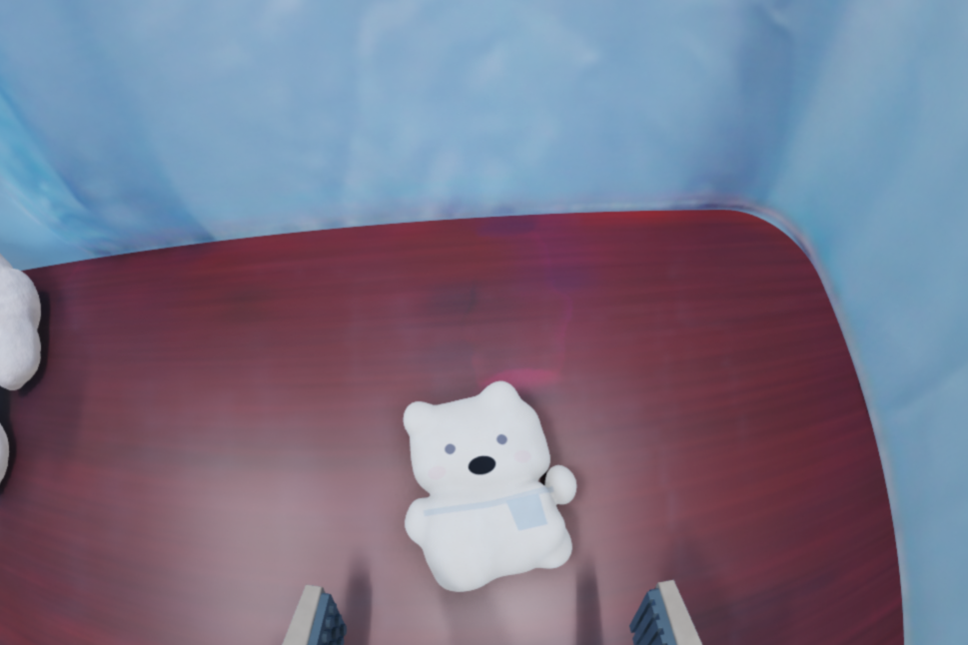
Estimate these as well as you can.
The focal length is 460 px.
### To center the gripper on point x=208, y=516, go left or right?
Left

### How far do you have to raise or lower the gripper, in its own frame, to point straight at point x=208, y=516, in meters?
Down 0.038 meters

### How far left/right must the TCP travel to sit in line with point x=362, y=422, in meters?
Left 0.050 meters

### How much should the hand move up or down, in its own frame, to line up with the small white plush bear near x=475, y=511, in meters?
Down 0.011 meters

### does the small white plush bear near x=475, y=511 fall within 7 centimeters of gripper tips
Yep

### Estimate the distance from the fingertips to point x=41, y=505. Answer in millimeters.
237 millimeters

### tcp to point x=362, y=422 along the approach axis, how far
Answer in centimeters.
7.9 centimeters

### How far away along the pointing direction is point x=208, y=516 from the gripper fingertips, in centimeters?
4.0 centimeters

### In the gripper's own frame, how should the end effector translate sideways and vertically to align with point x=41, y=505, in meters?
Left 0.230 meters and down 0.050 meters

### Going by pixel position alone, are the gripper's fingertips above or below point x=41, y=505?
Below

